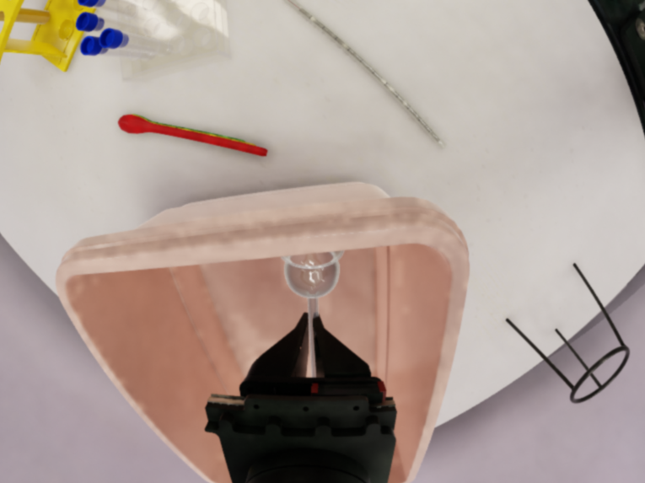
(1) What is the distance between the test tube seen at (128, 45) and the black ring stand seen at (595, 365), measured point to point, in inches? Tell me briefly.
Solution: They're about 17.3 inches apart.
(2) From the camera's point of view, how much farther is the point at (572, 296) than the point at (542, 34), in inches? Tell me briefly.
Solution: 5.0 inches.
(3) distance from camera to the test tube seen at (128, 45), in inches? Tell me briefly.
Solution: Its depth is about 5.2 inches.
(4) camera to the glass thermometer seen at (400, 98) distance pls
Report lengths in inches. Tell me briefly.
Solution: Roughly 8.2 inches.
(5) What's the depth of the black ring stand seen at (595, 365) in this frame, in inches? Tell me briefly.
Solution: Maybe 7.2 inches.
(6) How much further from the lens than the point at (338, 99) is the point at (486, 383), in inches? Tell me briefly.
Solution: by 6.2 inches
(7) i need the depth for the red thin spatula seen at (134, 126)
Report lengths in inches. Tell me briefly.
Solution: 8.3 inches.
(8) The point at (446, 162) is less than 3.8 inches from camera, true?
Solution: No.
